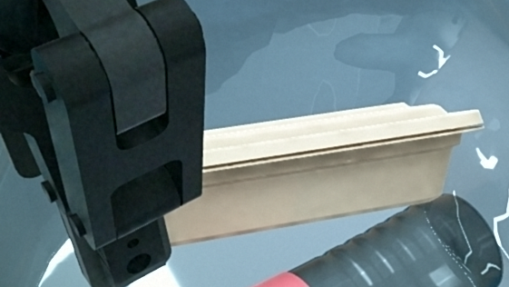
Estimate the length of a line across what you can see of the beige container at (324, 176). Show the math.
Physical size ≈ 4.7 cm
Edges: (314, 115), (332, 218)
Apparent size = √((332 − 314)² + (218 − 115)²) = 105 px
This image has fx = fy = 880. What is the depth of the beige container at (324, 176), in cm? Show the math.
Distance = focal length × physical size ÷ apparent size = 880 × 4.7 ÷ 105 = 39.4 cm
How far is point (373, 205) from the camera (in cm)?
39.1
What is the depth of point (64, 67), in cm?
13.1
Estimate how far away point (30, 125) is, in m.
0.176
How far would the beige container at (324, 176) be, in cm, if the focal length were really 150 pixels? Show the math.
Distance = focal length × physical size ÷ apparent size = 150 × 4.7 ÷ 105 = 6.7 cm
